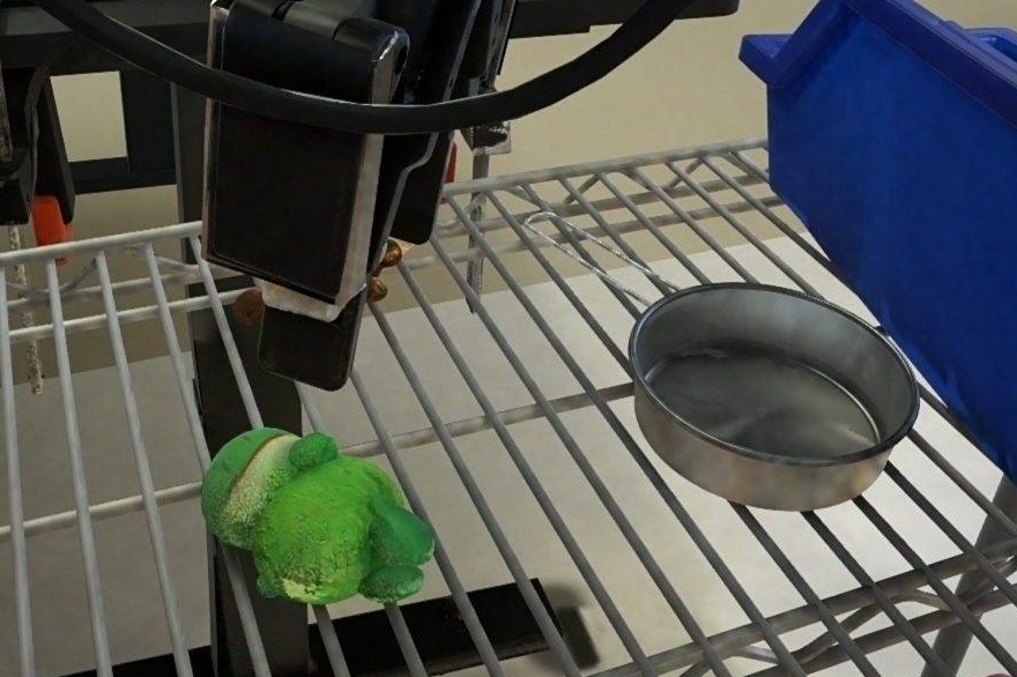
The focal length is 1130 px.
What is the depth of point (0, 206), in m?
0.587
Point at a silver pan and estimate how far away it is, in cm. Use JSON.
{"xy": [715, 351], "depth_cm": 43.6}
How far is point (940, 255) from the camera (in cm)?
40.2
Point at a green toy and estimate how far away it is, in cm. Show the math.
Pixel: (317, 557)
Edge pixels: (201, 507), (428, 528)
Size in pixels = √((428 - 201)² + (528 - 507)²) = 228 px
True size ≈ 7.0 cm
Distance = focal length × true size / size in pixels = 1130 × 7.0 / 228 = 34.7 cm
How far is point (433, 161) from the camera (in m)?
0.314
